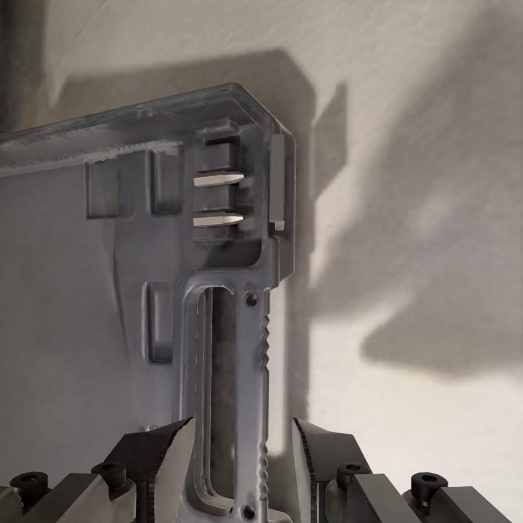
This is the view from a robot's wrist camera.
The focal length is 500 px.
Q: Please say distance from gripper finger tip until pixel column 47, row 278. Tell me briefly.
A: 17.8 cm from the fingertips.
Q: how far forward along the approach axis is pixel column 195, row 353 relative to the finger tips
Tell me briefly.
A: Looks like 5.2 cm.
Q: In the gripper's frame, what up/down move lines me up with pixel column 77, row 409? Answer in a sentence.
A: Move 2.8 cm down.
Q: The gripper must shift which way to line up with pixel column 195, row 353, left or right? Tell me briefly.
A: Looks like left.
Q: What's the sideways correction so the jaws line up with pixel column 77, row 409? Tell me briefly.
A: Should be 9.3 cm left.
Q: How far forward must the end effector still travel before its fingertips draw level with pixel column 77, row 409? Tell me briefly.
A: Still 10.9 cm.
